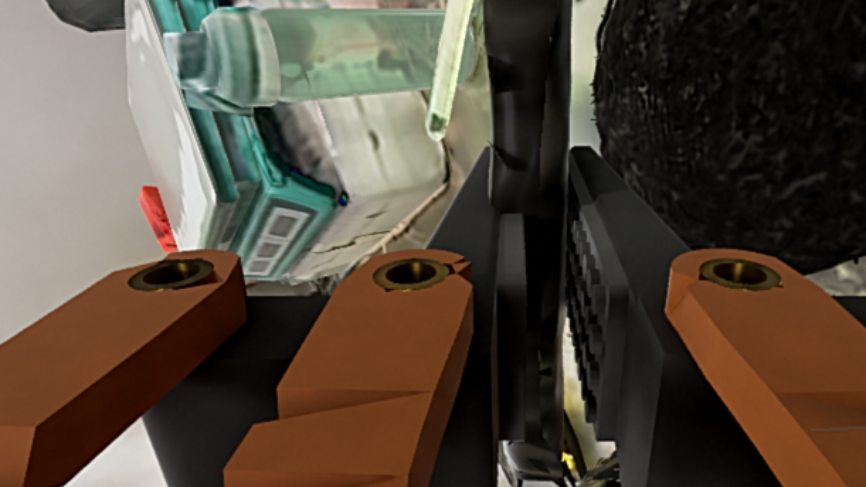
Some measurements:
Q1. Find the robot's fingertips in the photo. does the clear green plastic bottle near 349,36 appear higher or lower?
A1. Higher

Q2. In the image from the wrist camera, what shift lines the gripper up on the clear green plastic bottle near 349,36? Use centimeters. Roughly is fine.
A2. 13 cm left and 2 cm up

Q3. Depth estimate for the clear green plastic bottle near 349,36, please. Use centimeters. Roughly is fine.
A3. 41 cm

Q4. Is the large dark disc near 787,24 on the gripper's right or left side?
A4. Right

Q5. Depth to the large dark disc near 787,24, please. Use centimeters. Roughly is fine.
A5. 26 cm

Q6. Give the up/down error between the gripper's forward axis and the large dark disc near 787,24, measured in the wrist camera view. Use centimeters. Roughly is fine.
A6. 3 cm up

